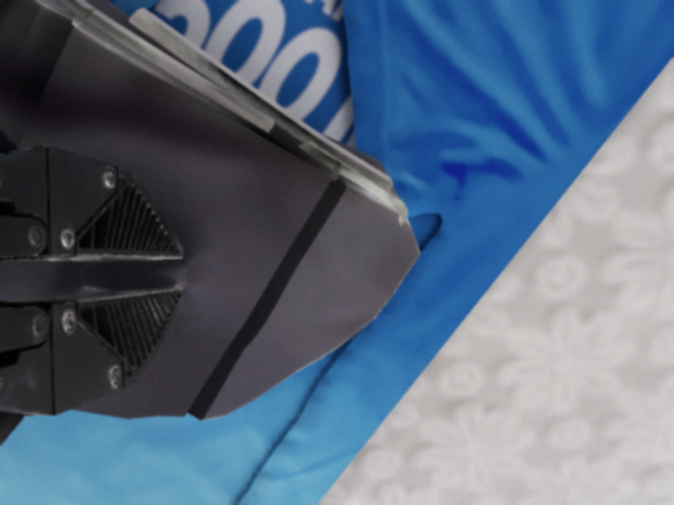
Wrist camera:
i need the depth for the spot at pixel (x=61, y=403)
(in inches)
5.0 inches
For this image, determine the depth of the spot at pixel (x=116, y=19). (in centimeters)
21.5 centimeters
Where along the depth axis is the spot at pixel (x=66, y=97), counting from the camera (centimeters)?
19.2 centimeters
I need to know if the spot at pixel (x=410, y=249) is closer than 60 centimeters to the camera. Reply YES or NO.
YES
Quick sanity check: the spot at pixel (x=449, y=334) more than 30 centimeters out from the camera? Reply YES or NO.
YES
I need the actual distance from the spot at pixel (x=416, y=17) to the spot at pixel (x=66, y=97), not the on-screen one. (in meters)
0.171 meters
